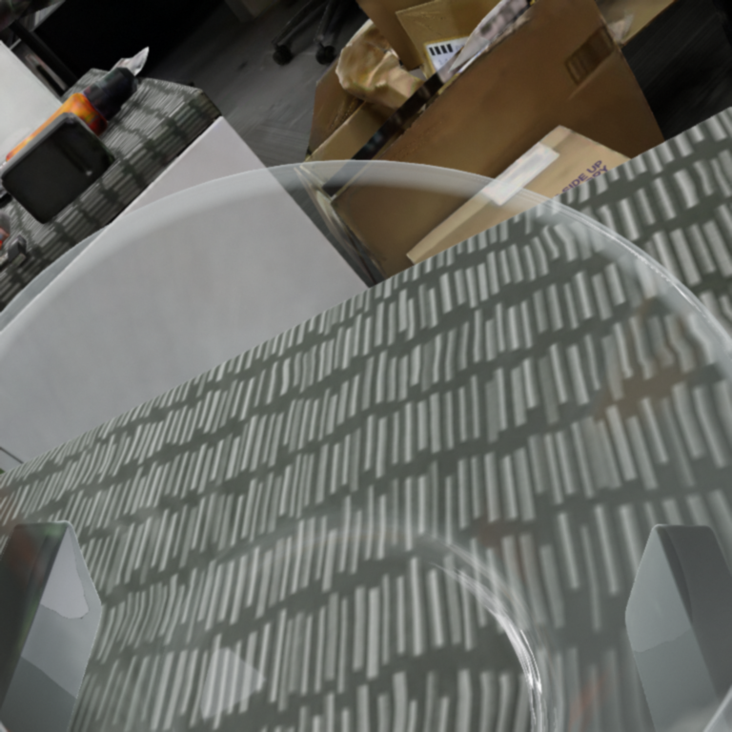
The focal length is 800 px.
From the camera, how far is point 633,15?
1.179 meters

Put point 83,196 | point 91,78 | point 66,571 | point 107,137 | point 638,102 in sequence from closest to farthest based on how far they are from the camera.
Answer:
point 66,571 < point 83,196 < point 107,137 < point 638,102 < point 91,78

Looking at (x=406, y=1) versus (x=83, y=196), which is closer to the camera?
(x=83, y=196)

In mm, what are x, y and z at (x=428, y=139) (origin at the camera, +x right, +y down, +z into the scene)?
(84, -305, 1084)

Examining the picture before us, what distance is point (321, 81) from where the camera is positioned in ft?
4.628

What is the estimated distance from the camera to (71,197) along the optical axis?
90.5 cm

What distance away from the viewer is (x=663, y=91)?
1.407 meters

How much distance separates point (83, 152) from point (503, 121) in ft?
1.846

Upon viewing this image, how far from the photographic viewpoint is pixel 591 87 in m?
1.139

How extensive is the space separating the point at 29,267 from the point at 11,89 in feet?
1.540

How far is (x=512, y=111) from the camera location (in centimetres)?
111.7

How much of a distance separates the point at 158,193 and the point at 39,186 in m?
0.128

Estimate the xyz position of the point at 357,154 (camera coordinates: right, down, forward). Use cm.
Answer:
(-1.0, -27.4, 104.3)

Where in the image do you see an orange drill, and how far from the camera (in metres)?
(65, 137), 0.878 metres

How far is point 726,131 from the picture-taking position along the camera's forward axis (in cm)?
29.5

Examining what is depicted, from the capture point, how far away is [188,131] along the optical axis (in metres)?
0.920

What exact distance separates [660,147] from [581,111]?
0.904 m

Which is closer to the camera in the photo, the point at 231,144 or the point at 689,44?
the point at 231,144
